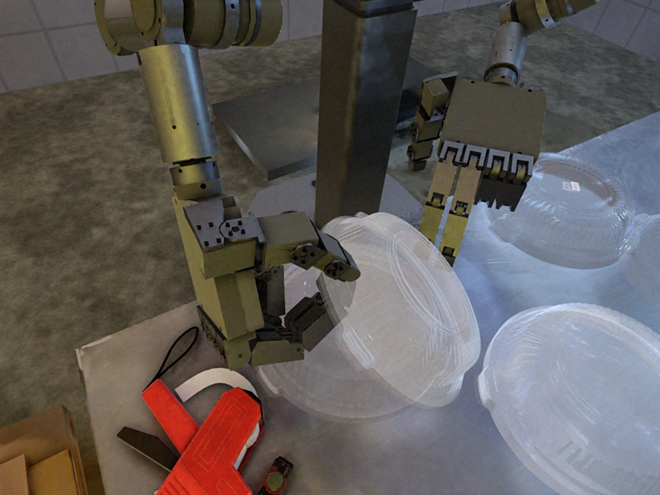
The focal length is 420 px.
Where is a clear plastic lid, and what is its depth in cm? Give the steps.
Location: (443, 325)
Opposite edges: (372, 213), (435, 406)
Apparent size = √((435 - 372)² + (406 - 213)²) = 203 px
True size ≈ 21.0 cm
Distance from the camera = focal length × true size / apparent size = 420 × 21.0 / 203 = 43.4 cm
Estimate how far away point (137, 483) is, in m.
0.423
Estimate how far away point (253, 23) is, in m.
0.386
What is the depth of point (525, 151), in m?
0.533
